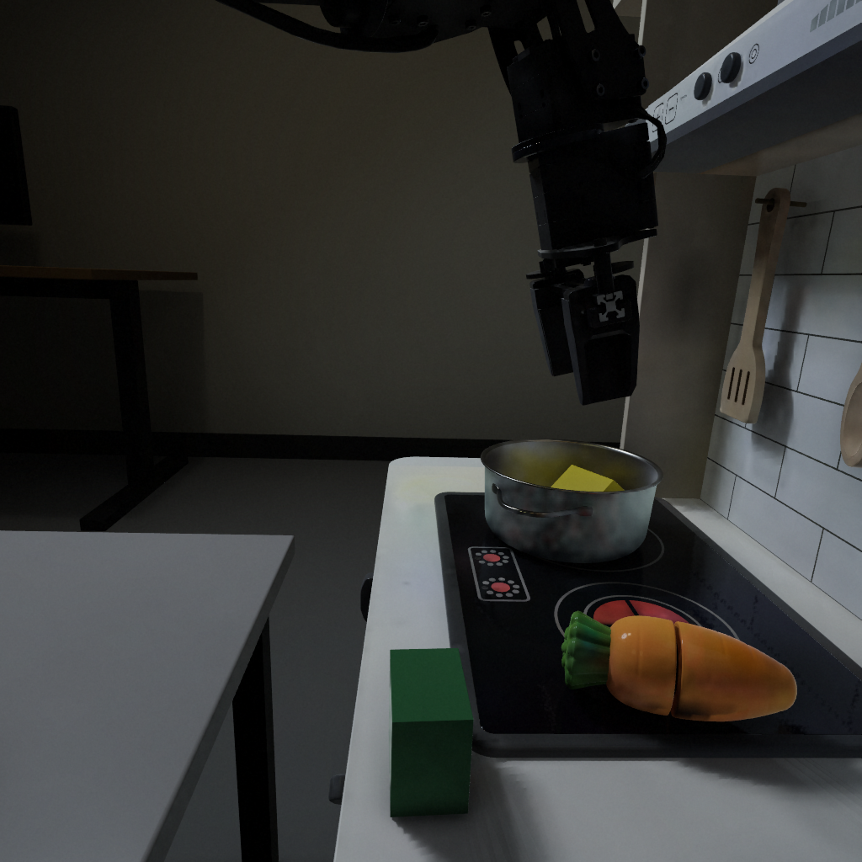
From the camera's viewpoint, the closer of the wooden slotted spatula and the carrot is the carrot.
The silver metal pot is at a depth of 36 cm.
Side to side, the width of the green block seen at column 424, row 736 is about 3 cm.
The camera sees the green block seen at column 424, row 736 at a depth of 19 cm.
The real width of the carrot is roughly 4 cm.
